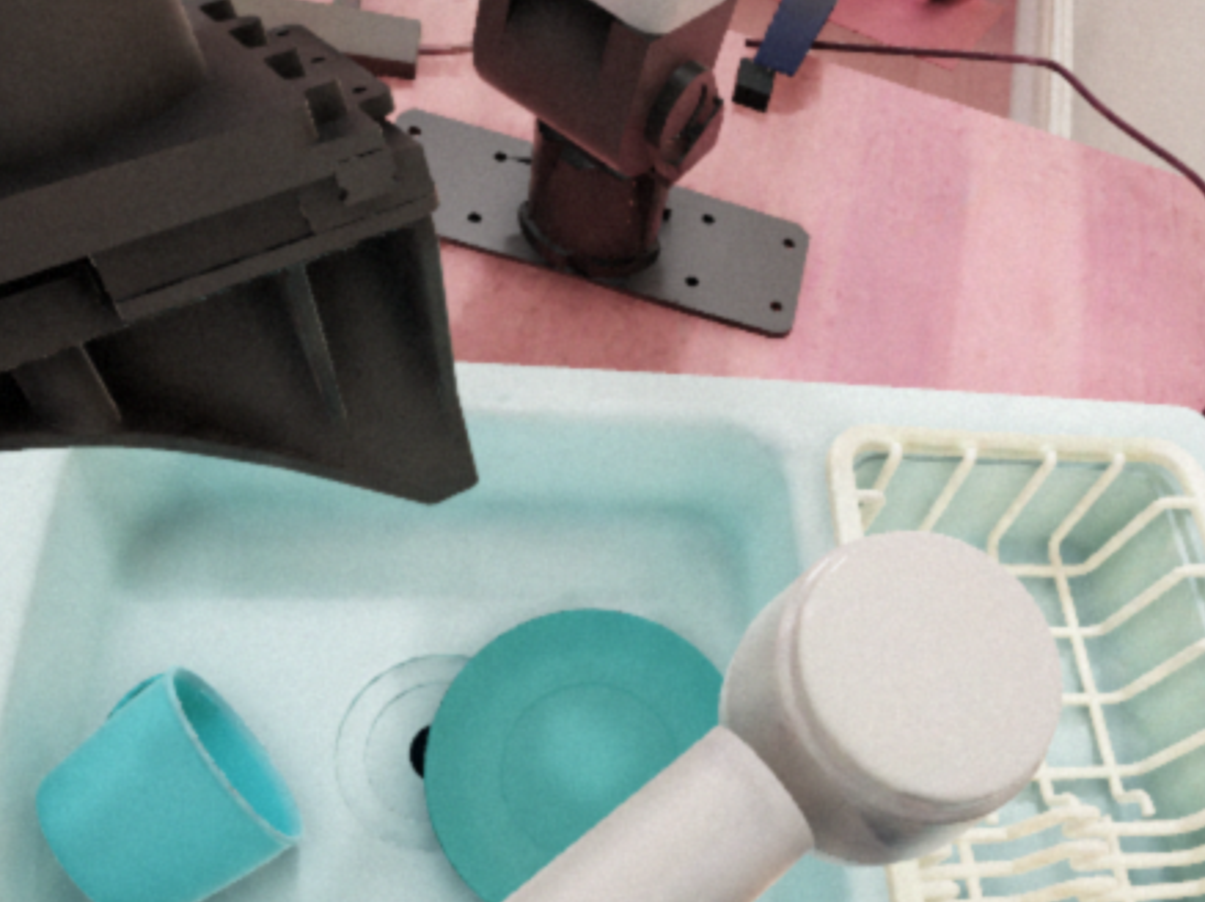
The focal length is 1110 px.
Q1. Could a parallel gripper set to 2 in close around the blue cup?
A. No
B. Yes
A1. A

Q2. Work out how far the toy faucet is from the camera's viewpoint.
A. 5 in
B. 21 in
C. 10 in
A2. A

